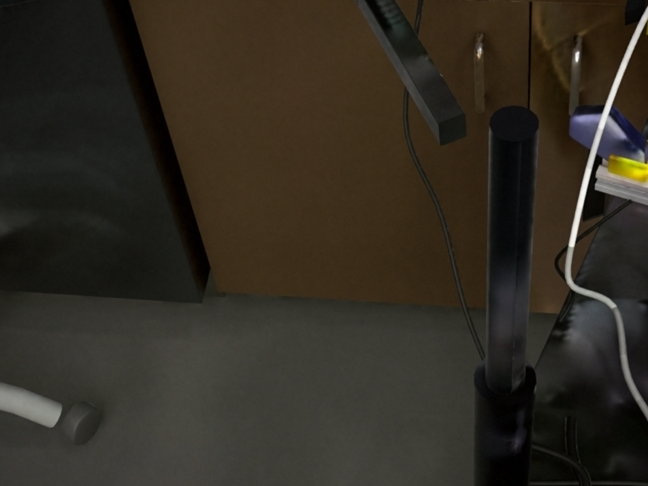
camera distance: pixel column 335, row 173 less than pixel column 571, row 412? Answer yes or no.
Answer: no
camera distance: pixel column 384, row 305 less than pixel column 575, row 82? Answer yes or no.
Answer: no
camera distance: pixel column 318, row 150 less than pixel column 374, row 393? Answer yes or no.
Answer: yes
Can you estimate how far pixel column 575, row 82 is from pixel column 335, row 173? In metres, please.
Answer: about 0.38 metres
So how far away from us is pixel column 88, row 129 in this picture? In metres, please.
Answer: about 1.73 metres
